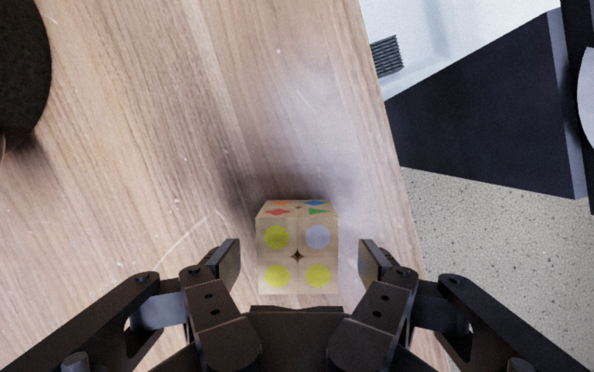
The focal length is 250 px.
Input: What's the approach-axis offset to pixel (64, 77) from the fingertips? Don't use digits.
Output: Forty-nine millimetres
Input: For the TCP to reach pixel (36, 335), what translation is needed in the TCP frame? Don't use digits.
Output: Left: two hundred twenty-nine millimetres, down: ninety-nine millimetres and forward: forty-nine millimetres
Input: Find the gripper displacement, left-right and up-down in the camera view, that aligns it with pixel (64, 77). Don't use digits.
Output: Left: one hundred seventy-three millimetres and up: one hundred fourteen millimetres
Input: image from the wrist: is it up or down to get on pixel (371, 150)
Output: Up
